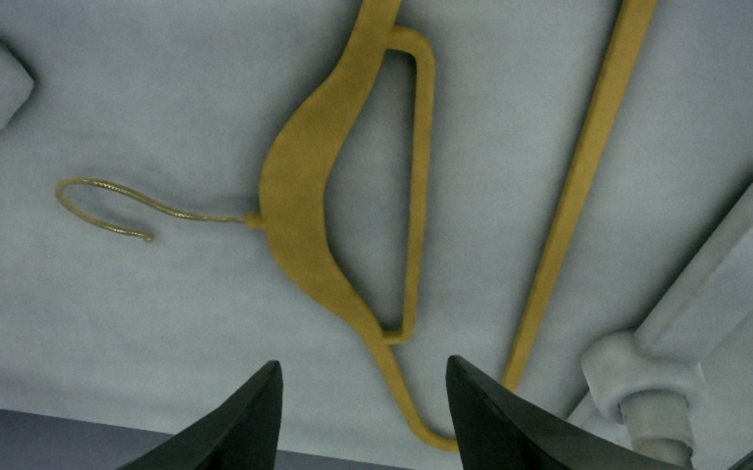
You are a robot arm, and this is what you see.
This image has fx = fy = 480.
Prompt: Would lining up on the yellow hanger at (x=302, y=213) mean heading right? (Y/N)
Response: N.

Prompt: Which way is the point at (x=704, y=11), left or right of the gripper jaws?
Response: Right.

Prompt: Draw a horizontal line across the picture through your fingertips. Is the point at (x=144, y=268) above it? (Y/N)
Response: Y.

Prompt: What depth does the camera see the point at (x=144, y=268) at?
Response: 25.5 centimetres.

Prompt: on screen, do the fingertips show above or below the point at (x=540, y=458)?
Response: Above.

